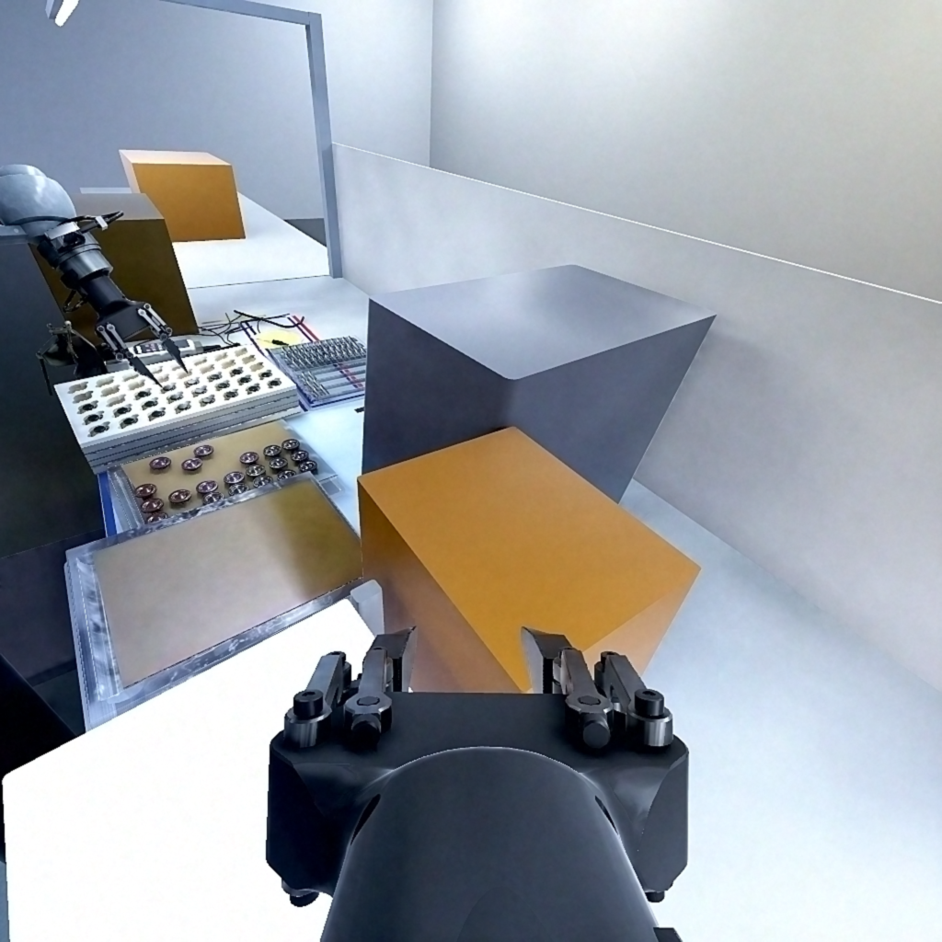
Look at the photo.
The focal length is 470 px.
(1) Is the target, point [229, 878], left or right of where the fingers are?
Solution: Left.
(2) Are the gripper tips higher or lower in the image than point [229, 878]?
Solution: Higher.
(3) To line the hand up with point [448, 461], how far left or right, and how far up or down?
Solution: Left 1.5 centimeters; up 9.1 centimeters.
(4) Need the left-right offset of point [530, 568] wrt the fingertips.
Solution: Right 4.5 centimeters.
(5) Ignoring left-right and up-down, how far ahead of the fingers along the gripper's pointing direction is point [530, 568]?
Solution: Around 11.1 centimeters.
